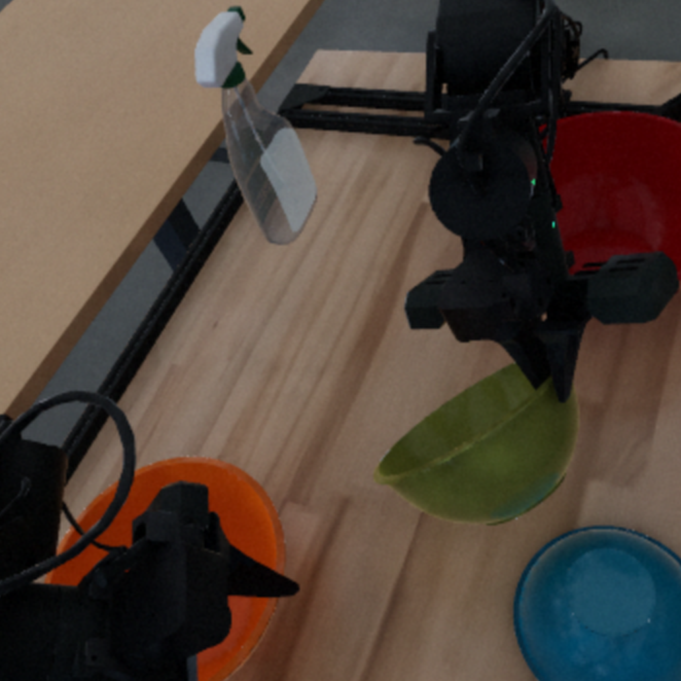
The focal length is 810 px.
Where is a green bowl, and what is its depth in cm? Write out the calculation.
Location: (489, 477)
Edges: (414, 505), (577, 396)
Apparent size = √((577 - 414)² + (505 - 396)²) = 196 px
Physical size ≈ 14.8 cm
Depth = focal length · physical size / apparent size = 810 · 14.8 / 196 = 61.2 cm
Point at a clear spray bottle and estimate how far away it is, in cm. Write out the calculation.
Location: (279, 156)
Edges: (212, 21), (298, 237)
Apparent size = √((298 - 212)² + (237 - 21)²) = 232 px
Physical size ≈ 28.4 cm
Depth = focal length · physical size / apparent size = 810 · 28.4 / 232 = 99.2 cm
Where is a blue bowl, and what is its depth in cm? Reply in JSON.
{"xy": [586, 621], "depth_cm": 60.7}
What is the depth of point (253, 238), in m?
1.058
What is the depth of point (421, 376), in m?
0.859
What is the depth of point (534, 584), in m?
0.660
